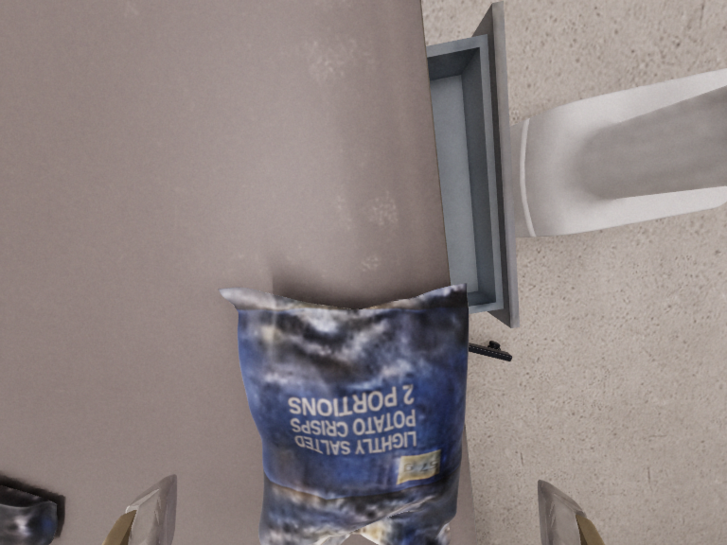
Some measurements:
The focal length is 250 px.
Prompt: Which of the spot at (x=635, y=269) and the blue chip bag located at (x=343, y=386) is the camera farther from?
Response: spot at (x=635, y=269)

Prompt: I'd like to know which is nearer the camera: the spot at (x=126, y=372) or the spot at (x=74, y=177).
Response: spot at (x=74, y=177)

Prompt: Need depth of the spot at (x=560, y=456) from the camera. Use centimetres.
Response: 122.7

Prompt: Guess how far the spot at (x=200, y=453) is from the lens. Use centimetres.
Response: 18.7

